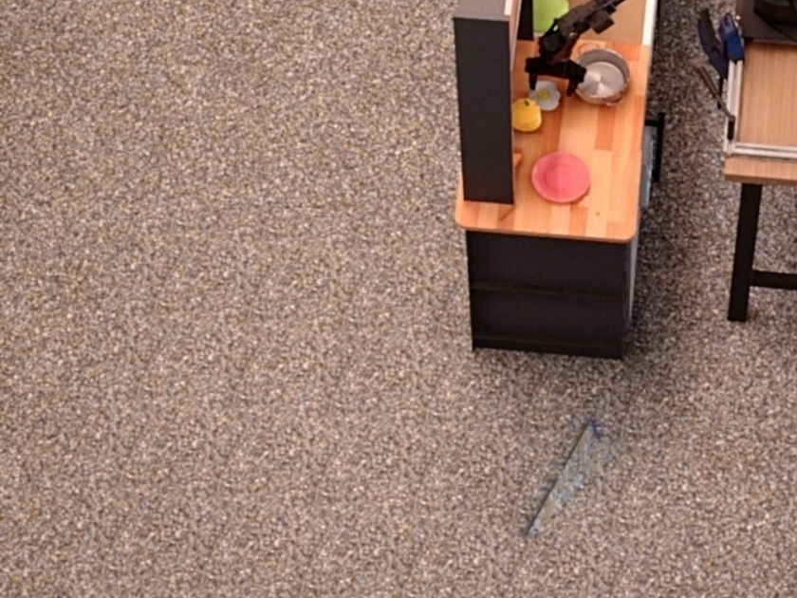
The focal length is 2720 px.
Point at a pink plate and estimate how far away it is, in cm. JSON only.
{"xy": [567, 173], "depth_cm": 445.1}
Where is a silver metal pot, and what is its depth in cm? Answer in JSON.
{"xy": [606, 65], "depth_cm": 456.7}
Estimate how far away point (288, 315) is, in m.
4.93
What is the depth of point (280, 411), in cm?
482.1
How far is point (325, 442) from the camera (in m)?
4.79
